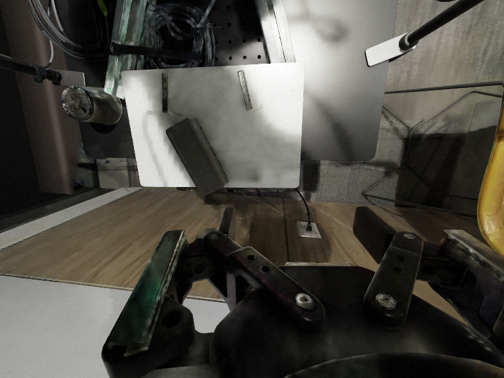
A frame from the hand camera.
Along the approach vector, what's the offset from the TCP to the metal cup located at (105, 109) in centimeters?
about 26.5 centimetres
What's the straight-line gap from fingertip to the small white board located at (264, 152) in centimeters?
about 22.2 centimetres
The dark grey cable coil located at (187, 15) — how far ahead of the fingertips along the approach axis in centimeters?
about 27.5 centimetres
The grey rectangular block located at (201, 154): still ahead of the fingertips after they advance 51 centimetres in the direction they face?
no
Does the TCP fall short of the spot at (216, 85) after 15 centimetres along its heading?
yes
